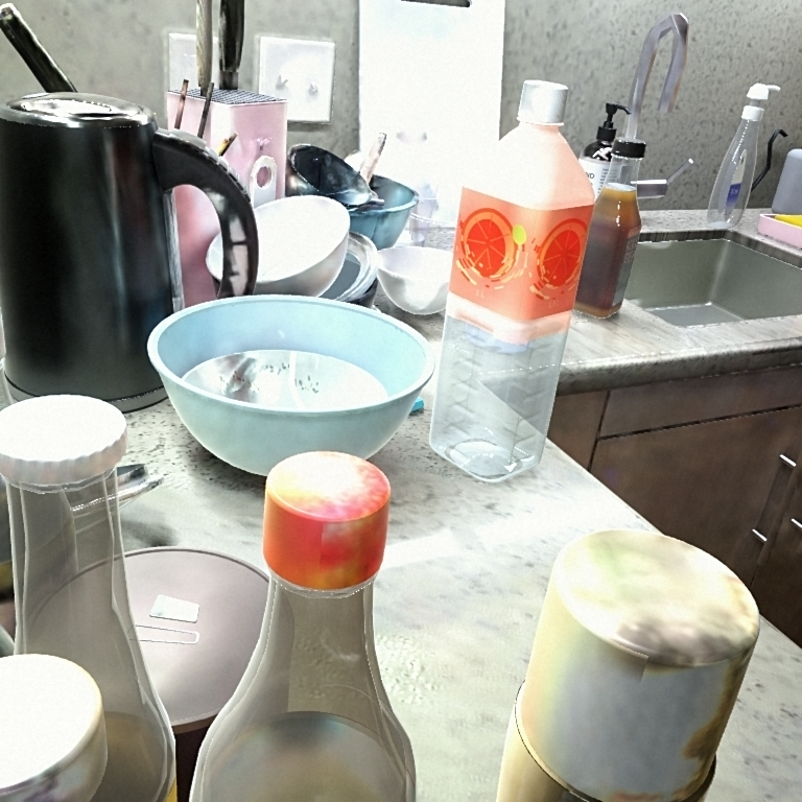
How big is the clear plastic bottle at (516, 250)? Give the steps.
Actual span ≈ 27.5 cm
Edge pixels: (472, 476), (542, 122)
Apparent span = √((542 - 472)² + (476 - 122)²) = 361 px
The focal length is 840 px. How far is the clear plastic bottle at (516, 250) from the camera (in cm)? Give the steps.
Depth = focal length · actual span / apparent span = 840 · 27.5 / 361 = 64.0 cm
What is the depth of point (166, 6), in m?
1.133
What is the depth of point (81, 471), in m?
0.184
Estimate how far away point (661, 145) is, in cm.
162.4
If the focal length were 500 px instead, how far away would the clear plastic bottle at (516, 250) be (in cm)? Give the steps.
Depth = focal length · actual span / apparent span = 500 · 27.5 / 361 = 38.1 cm
